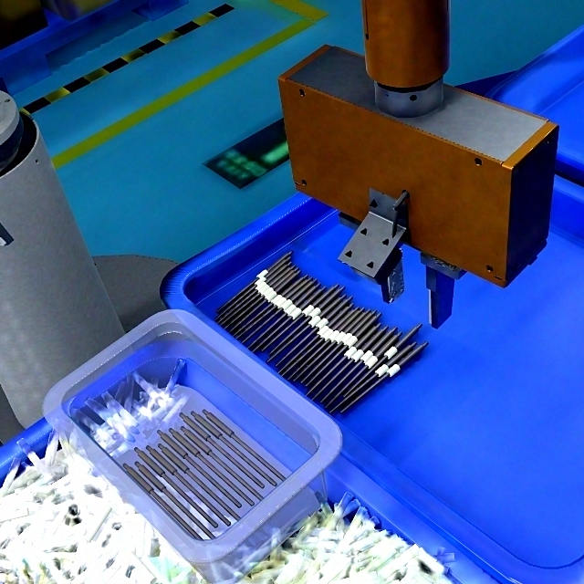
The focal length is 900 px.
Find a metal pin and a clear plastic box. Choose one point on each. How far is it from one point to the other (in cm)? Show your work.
Metal pin: at (158, 483), depth ~ 59.5 cm
Clear plastic box: at (170, 329), depth ~ 62.6 cm
Offset across the image ~ 10.0 cm
Depth offset = 62.6 - 59.5 = 3.1 cm
Distance = sqrt(offset across the image**2 + depth offset**2) = sqrt(10.0**2 + 3.1**2) = 10.5 cm
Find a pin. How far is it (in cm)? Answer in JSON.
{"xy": [319, 317], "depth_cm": 69.5}
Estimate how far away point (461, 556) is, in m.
0.509
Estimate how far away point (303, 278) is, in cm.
72.9
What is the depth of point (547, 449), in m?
0.589
